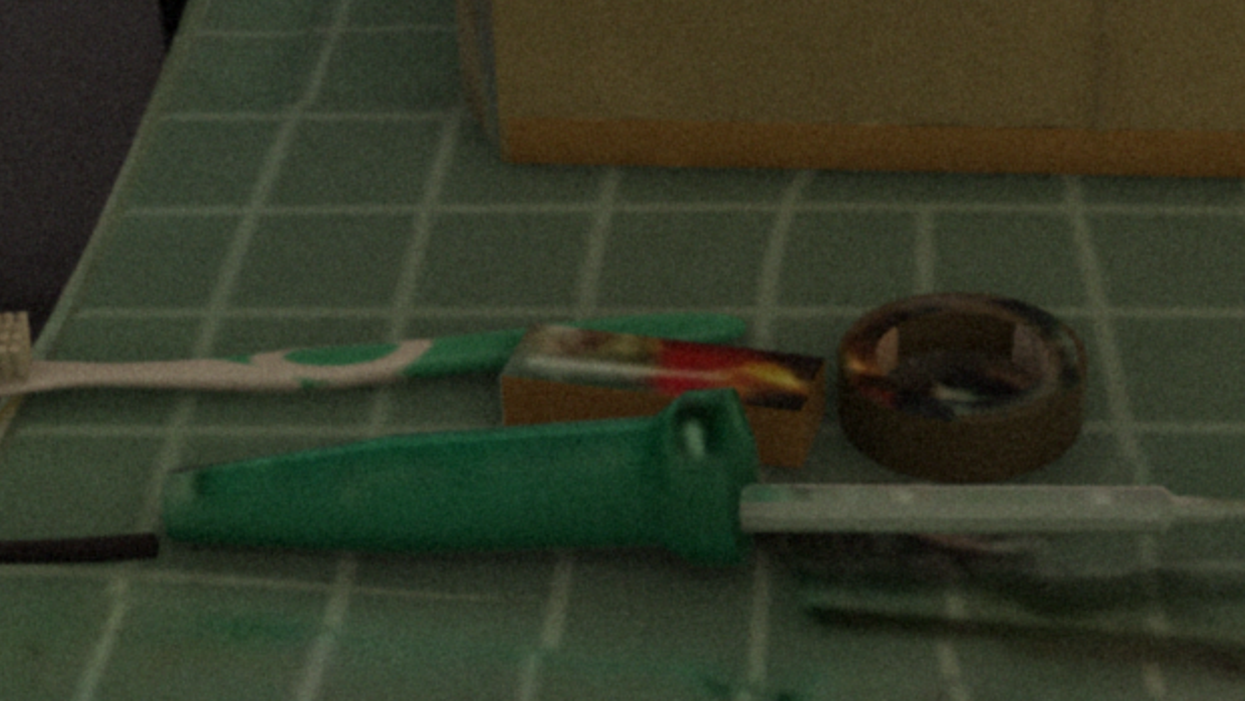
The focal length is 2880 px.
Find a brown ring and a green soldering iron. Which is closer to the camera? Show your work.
Brown ring: pixel (999, 372), depth ≈ 67.8 cm
Green soldering iron: pixel (533, 495), depth ≈ 60.0 cm
Depths: 60.0 < 67.8
Answer: green soldering iron
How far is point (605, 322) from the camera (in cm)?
68.3
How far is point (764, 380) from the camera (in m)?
0.65
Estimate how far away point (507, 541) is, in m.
0.61
